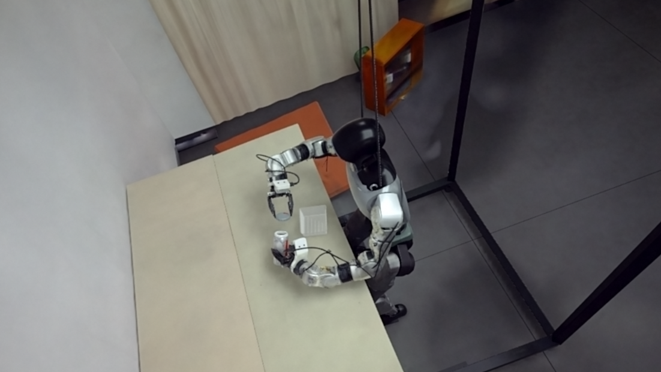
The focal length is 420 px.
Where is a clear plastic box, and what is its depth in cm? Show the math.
Position in the image: (310, 220)
Endpoints: (312, 206), (313, 235)
Span in the image = sqrt((313 - 312)^2 + (235 - 206)^2) = 29 px
Real span: about 10.9 cm
Distance from the camera = focal length * real span / span in the image = 420 * 10.9 / 29 = 157.9 cm
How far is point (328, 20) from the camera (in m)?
2.71
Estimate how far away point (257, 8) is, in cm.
251.4
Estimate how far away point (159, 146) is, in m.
2.66
